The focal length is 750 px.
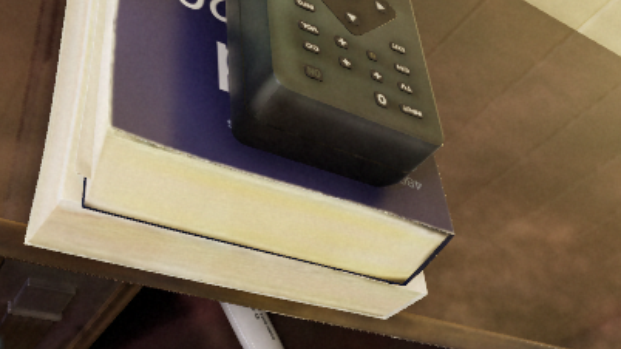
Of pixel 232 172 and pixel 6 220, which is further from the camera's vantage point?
pixel 6 220

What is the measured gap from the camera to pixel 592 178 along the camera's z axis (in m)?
0.424

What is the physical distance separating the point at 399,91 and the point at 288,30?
3.5 centimetres

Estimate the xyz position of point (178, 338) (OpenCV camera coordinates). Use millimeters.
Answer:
(-63, 78, 360)

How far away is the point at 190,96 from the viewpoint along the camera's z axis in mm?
200

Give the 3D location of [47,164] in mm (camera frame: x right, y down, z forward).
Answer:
(-76, -3, 226)

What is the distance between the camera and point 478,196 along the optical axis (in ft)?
1.144

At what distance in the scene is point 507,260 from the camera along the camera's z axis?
33.4cm

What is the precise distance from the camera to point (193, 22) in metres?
0.220

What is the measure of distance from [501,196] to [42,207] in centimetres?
22.2

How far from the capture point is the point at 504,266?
1.083ft

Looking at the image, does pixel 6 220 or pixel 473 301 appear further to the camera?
pixel 473 301

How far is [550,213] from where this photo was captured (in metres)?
0.377

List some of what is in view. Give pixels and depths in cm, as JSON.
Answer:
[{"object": "black remote control", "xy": [291, 59], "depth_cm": 18.7}]

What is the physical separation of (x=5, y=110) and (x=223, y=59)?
7.0cm

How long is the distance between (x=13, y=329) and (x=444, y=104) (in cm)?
22.0

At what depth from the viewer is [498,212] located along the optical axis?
35.1cm
